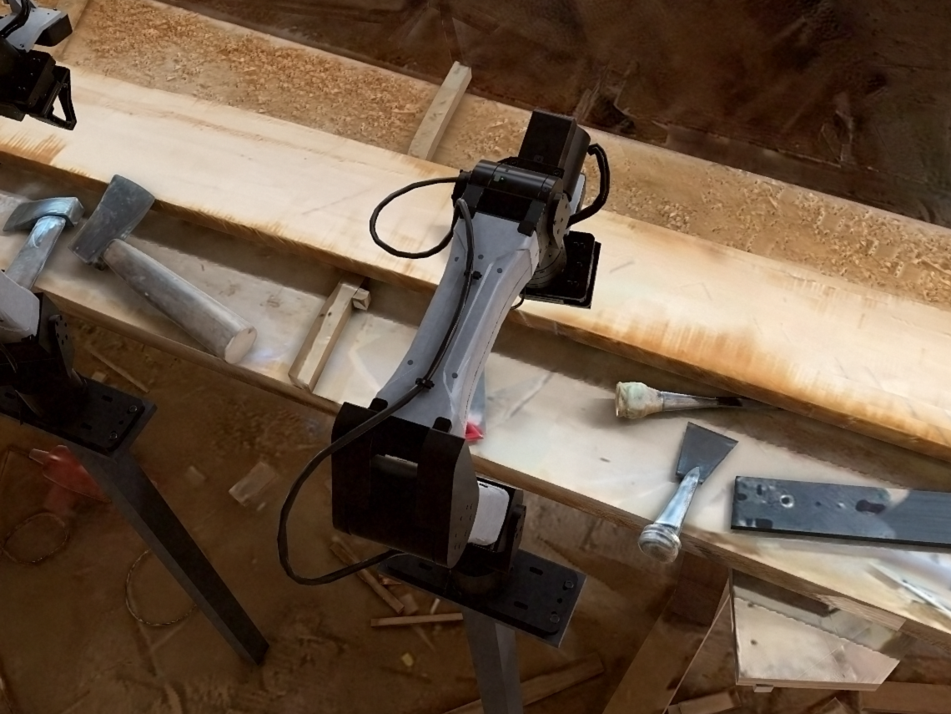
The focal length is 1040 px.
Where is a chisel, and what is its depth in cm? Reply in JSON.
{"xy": [639, 404], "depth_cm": 123.6}
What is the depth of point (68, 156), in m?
1.465
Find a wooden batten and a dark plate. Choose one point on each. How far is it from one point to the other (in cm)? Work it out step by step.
Wooden batten: at (304, 375), depth ≈ 127.9 cm
Dark plate: at (887, 512), depth ≈ 117.4 cm
Gap across the image ≈ 69.9 cm
Depth gap = 127.9 - 117.4 = 10.5 cm
Distance = √(gap across the image² + depth gap²) = √(69.9² + 10.5²) = 70.7 cm
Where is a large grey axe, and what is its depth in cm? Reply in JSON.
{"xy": [129, 264], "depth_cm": 137.0}
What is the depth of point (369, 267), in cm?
134.7
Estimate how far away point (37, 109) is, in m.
1.142
